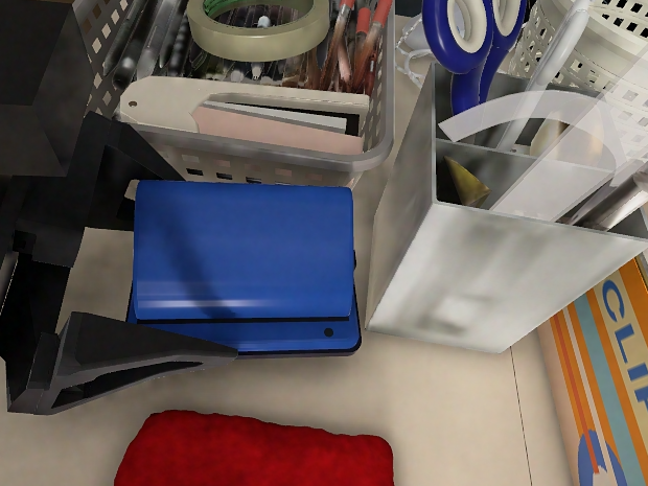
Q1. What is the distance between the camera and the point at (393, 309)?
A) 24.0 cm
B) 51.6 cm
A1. A) 24.0 cm

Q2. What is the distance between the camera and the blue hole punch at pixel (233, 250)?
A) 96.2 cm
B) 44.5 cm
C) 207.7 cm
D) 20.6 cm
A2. D) 20.6 cm

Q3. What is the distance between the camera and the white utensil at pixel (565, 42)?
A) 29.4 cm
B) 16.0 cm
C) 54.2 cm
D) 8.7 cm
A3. B) 16.0 cm

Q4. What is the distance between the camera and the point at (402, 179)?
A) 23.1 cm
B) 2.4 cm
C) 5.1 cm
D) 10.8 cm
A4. A) 23.1 cm

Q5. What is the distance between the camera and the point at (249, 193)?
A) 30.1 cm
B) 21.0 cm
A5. B) 21.0 cm

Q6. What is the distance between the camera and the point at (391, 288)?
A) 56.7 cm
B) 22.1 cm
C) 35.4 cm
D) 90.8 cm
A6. B) 22.1 cm

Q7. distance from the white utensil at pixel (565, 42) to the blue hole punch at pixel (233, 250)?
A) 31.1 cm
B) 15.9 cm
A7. B) 15.9 cm

